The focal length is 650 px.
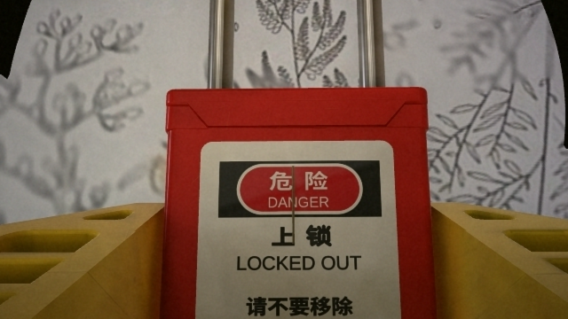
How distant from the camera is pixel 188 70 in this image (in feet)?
0.62

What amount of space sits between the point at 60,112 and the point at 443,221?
0.13 m

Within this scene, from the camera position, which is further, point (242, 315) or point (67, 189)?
point (67, 189)

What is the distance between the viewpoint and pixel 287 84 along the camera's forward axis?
7.17 inches

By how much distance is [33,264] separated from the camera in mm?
66

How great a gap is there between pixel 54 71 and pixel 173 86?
39 millimetres

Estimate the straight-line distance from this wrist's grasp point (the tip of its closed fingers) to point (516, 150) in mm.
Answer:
83

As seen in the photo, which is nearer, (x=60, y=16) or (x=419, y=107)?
(x=419, y=107)

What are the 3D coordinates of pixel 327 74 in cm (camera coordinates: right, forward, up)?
(1.2, 18.2, 2.4)

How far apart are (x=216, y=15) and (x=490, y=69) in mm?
98

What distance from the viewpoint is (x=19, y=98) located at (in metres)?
0.19

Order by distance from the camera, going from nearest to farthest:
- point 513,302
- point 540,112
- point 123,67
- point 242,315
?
point 513,302, point 242,315, point 540,112, point 123,67

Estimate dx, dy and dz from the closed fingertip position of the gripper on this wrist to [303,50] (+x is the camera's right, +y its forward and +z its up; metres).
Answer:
(0.004, 0.085, 0.044)

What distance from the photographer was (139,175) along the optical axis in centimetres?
17.2

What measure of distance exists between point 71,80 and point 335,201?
0.418ft

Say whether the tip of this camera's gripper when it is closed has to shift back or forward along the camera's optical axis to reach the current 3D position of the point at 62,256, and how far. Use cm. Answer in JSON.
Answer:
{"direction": "back", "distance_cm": 3.6}

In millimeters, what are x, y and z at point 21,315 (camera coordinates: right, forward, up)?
(-21, 50, -12)

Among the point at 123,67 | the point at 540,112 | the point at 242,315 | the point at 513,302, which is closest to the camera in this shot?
the point at 513,302

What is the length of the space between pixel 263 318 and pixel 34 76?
0.14m

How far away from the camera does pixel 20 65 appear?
7.78 inches

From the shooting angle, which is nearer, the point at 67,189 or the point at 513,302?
the point at 513,302

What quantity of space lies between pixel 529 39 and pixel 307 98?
11.2 cm

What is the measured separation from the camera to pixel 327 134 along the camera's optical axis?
93 millimetres

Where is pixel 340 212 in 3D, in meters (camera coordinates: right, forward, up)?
(0.008, 0.090, -0.007)

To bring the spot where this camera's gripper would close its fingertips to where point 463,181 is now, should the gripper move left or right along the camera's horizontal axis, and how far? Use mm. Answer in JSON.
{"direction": "right", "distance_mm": 43}

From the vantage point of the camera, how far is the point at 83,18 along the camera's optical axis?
20.5cm

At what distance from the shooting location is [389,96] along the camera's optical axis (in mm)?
93
